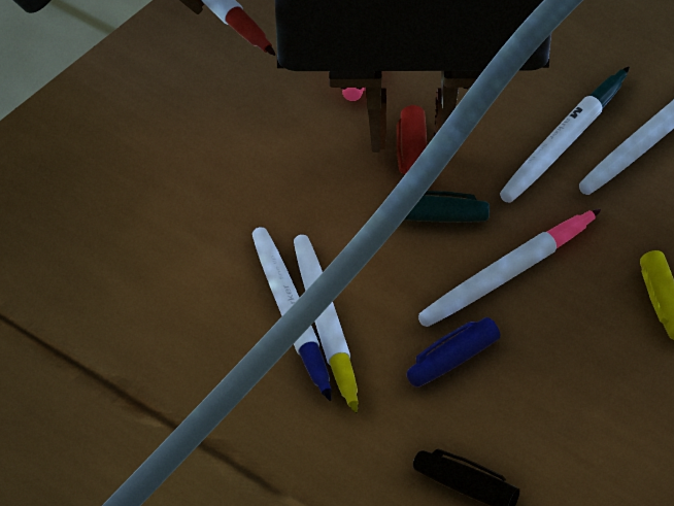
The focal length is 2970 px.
Which is closer: the yellow marker seen at (347, 388), the long thin grey cylinder seen at (236, 378)? That's the long thin grey cylinder.
Estimate the distance between the camera and the blue cap seen at (425, 369). Measure in meters. Looks like 1.5 m.
depth of the green marker seen at (523, 182)
Measure in meters. I'd estimate 1.6 m.
How much distance separates the camera from the black cap seen at (452, 471)? Measure in meters. Approximately 1.4 m.
How much distance lies between the long thin grey cylinder seen at (236, 378) and the blue cap seen at (425, 369), point to point? Measure in meters. Close to 0.6 m.
